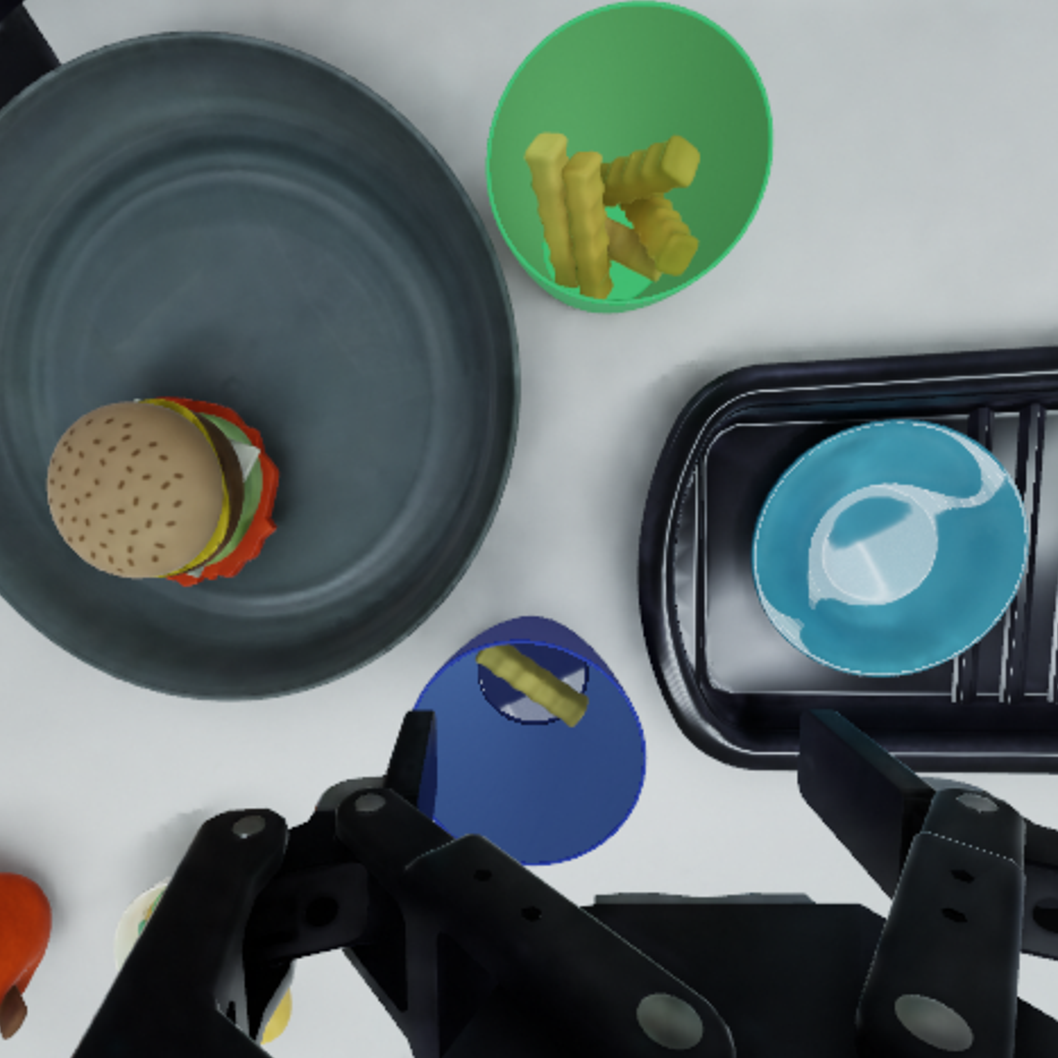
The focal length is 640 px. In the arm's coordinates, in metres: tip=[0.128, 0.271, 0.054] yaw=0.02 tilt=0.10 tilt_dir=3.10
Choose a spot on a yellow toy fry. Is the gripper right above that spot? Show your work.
Yellow toy fry: at (592, 245)
Where the gripper would land: (594, 660)
Gap right in the picture ≈ 0.000 m
Gap up in the picture ≈ 0.139 m
Picture right, in the arm's axes = (cos(yaw), sin(yaw)) = (cos(0.02), sin(0.02)) = (1.000, 0.020)
Picture up, in the arm's axes = (-sin(yaw), cos(yaw)) = (-0.020, 1.000)
Move = gap right * picture right + gap up * picture up = 0.000 * (1.000, 0.020) + 0.139 * (-0.020, 1.000) = (-0.003, 0.139) m
Target = tip + move = (0.128, 0.271) + (-0.003, 0.139) = (0.125, 0.410) m
Distance to move = sqrt((-0.003)^2 + 0.139^2) = 0.139 m
Lined up (within 0.02 m)? 0.139 >= 0.02, so no
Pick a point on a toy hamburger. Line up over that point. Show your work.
Toy hamburger: at (132, 470)
Where the gripper would land: (594, 660)
Gap right in the picture ≈ -0.158 m
Gap up in the picture ≈ 0.064 m
Picture right, in the arm's axes = (cos(yaw), sin(yaw)) = (cos(0.02), sin(0.02)) = (1.000, 0.020)
Picture up, in the arm's axes = (-sin(yaw), cos(yaw)) = (-0.020, 1.000)
Move = gap right * picture right + gap up * picture up = -0.158 * (1.000, 0.020) + 0.064 * (-0.020, 1.000) = (-0.159, 0.061) m
Target = tip + move = (0.128, 0.271) + (-0.159, 0.061) = (-0.031, 0.332) m
Distance to move = sqrt((-0.159)^2 + 0.061^2) = 0.170 m
Lined up to begin with (within 0.02 m)? 0.170 >= 0.02, so no
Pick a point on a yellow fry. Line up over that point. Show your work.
Yellow fry: at (513, 667)
Where the gripper would land: (594, 660)
Gap right in the picture ≈ -0.030 m
Gap up in the picture ≈ -0.021 m
Picture right, in the arm's axes = (cos(yaw), sin(yaw)) = (cos(0.02), sin(0.02)) = (1.000, 0.020)
Picture up, in the arm's axes = (-sin(yaw), cos(yaw)) = (-0.020, 1.000)
Move = gap right * picture right + gap up * picture up = -0.030 * (1.000, 0.020) + (-0.021) * (-0.020, 1.000) = (-0.030, -0.022) m
Target = tip + move = (0.128, 0.271) + (-0.030, -0.022) = (0.098, 0.249) m
Distance to move = sqrt((-0.030)^2 + (-0.022)^2) = 0.037 m
Lined up to begin with (within 0.02 m)? 0.037 >= 0.02, so no
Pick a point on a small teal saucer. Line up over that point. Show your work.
Small teal saucer: at (875, 551)
Where the gripper would land: (594, 660)
Gap right in the picture ≈ 0.113 m
Gap up in the picture ≈ 0.027 m
Picture right, in the arm's axes = (cos(yaw), sin(yaw)) = (cos(0.02), sin(0.02)) = (1.000, 0.020)
Picture up, in the arm's axes = (-sin(yaw), cos(yaw)) = (-0.020, 1.000)
Move = gap right * picture right + gap up * picture up = 0.113 * (1.000, 0.020) + 0.027 * (-0.020, 1.000) = (0.112, 0.029) m
Target = tip + move = (0.128, 0.271) + (0.112, 0.029) = (0.240, 0.300) m
Distance to move = sqrt(0.112^2 + 0.029^2) = 0.116 m
Lined up to begin with (within 0.02 m)? 0.116 >= 0.02, so no
